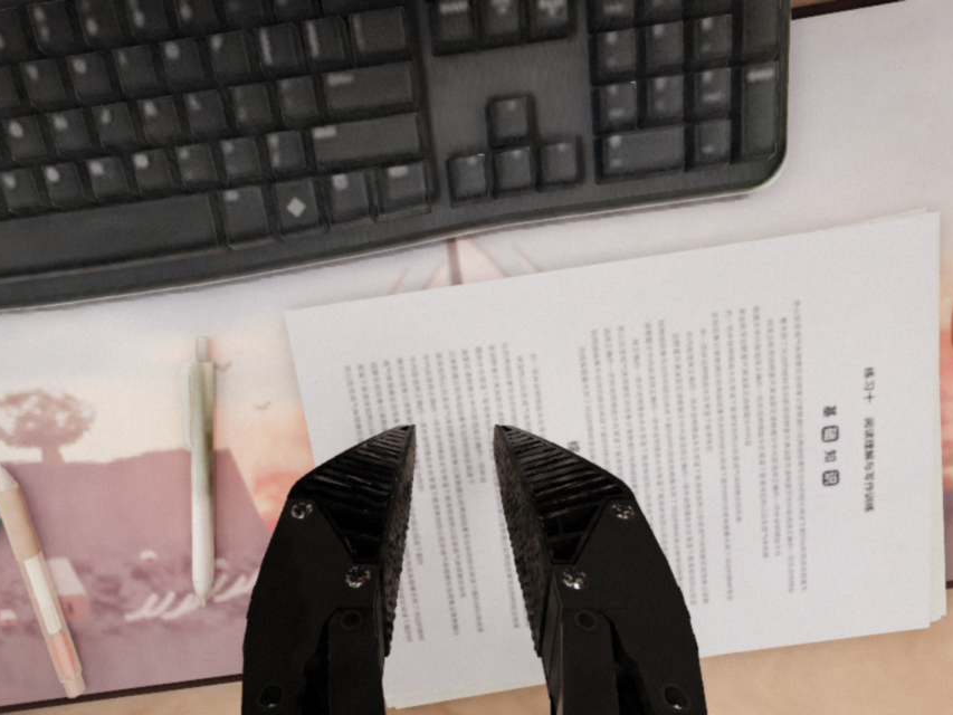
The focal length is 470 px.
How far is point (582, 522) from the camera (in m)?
0.112
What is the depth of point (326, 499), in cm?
11.3
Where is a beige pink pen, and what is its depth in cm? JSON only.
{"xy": [69, 671], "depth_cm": 25.3}
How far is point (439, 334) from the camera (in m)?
0.224
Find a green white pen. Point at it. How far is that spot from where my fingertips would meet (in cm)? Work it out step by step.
Where the fingertips would meet: at (455, 434), depth ≈ 16.3 cm
Green white pen: at (203, 434), depth ≈ 23.3 cm
Forward = object depth - fingertip depth = 23.3 - 16.3 = 7.0 cm
Right of the fingertips ≈ -12.1 cm
Down from the fingertips ≈ 1.1 cm
Total distance = √(forward² + right² + down²) = √(7.0² + (-12.1)² + 1.1²) = 14.0 cm
